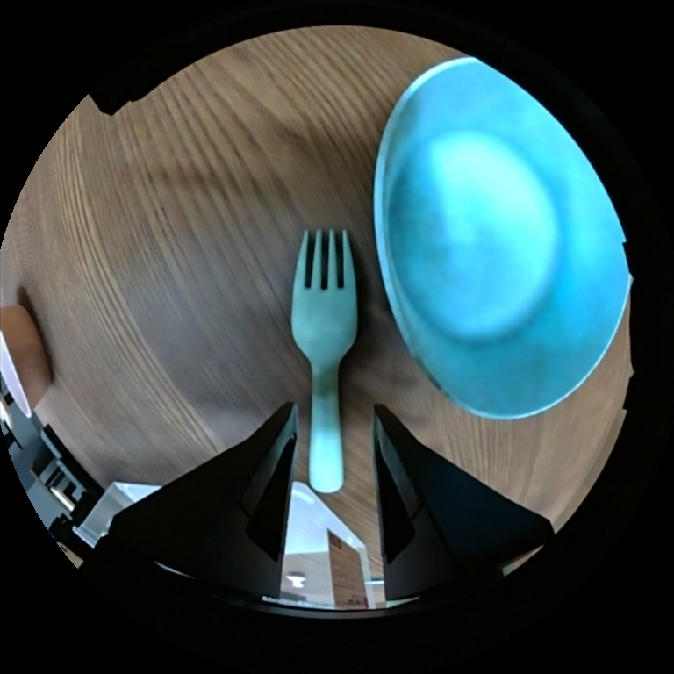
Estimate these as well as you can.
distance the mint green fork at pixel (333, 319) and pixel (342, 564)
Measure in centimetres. 16.9
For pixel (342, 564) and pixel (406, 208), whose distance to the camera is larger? pixel (342, 564)
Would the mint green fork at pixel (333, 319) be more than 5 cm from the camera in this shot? yes
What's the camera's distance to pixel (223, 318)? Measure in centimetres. 10.0
